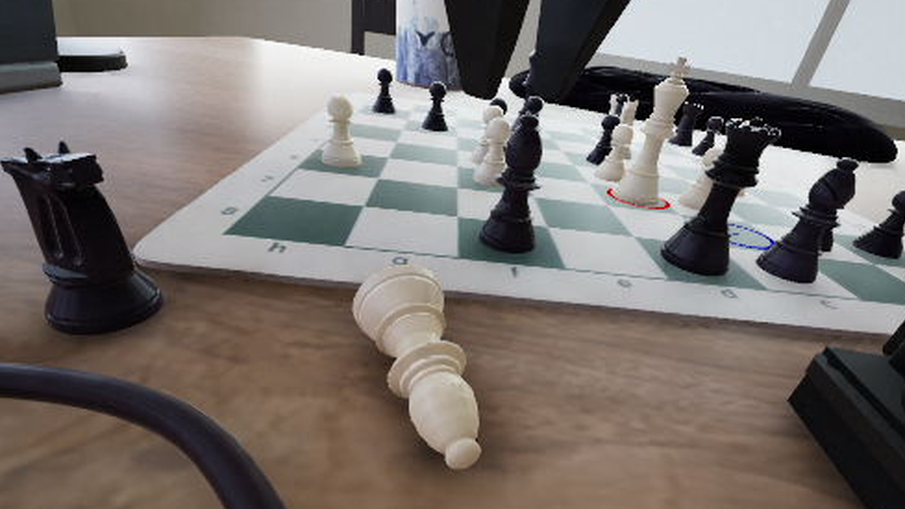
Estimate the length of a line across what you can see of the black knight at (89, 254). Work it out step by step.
Real span ≈ 4.0 cm
Edges: (57, 144), (112, 333)
Apparent span = √((112 - 57)² + (333 - 144)²) = 197 px
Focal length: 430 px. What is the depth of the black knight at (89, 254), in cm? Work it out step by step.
Depth = focal length · real span / apparent span = 430 · 4.0 / 197 = 8.7 cm
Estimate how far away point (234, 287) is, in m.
0.123
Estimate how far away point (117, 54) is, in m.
0.365
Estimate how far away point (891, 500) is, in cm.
8.0
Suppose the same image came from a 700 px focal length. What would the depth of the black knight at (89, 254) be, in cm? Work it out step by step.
Depth = focal length · real span / apparent span = 700 · 4.0 / 197 = 14.2 cm
